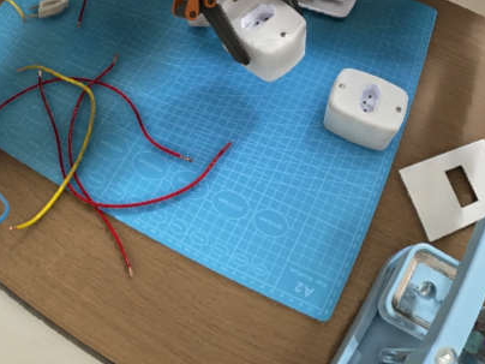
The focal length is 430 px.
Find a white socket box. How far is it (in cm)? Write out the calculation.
Location: (276, 33)
Endpoints: (241, 40), (303, 19)
Size in pixels = sqrt((303 - 241)^2 + (40 - 19)^2) = 65 px
True size: about 6.0 cm
Depth = focal length * true size / size in pixels = 430 * 6.0 / 65 = 39.7 cm
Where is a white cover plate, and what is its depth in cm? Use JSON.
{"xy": [433, 221], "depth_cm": 40.0}
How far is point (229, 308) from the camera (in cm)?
38.2
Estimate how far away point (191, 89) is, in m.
0.490
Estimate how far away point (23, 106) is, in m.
0.494
